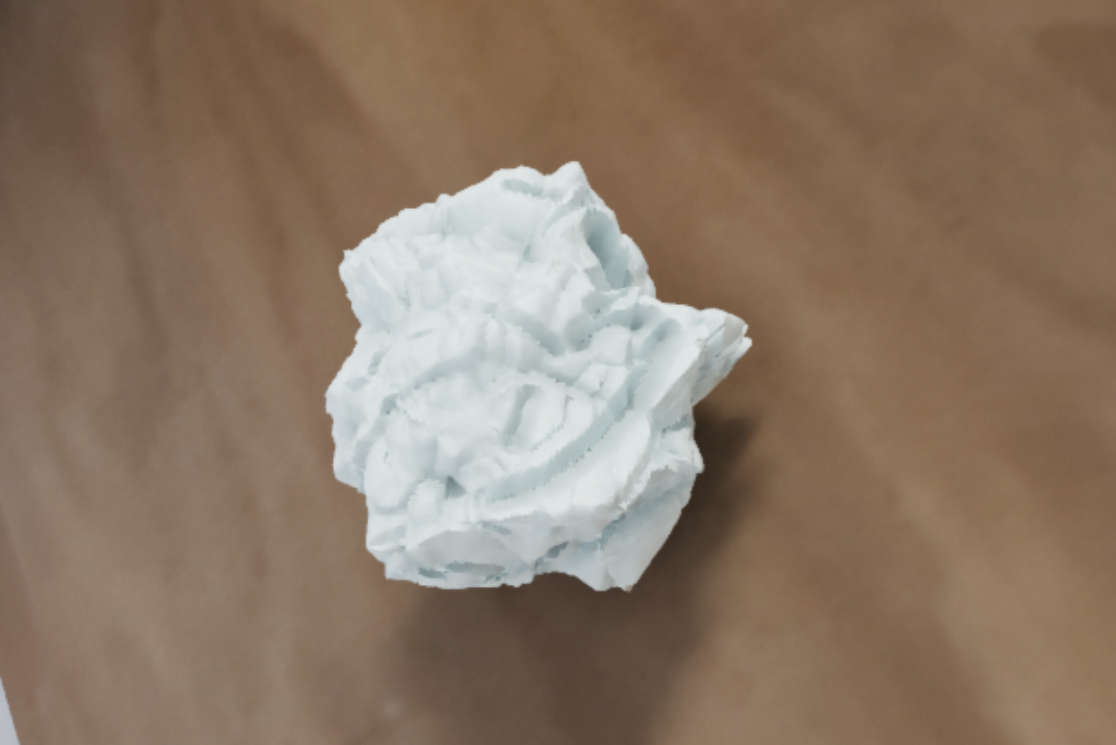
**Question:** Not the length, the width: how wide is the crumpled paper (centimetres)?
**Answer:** 6.1 cm

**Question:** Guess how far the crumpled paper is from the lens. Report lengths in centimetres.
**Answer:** 26.3 cm

